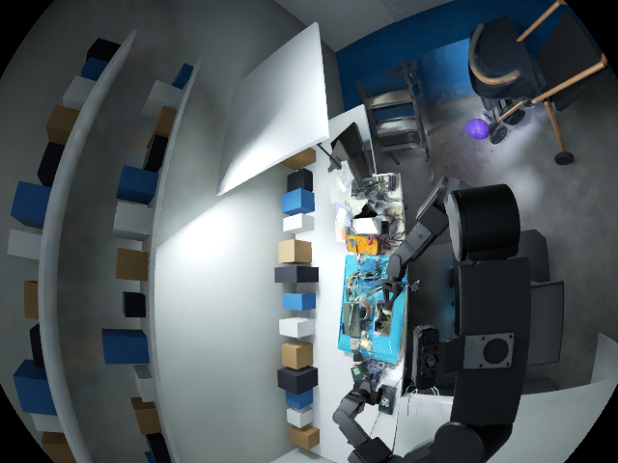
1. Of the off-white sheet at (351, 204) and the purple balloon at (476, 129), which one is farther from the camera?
Farther: the purple balloon
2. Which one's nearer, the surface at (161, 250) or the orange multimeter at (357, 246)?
The surface at (161, 250) is nearer.
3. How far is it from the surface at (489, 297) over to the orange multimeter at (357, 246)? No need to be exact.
That's roughly 79 cm.
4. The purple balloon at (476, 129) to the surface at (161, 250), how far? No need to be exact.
About 197 cm apart.
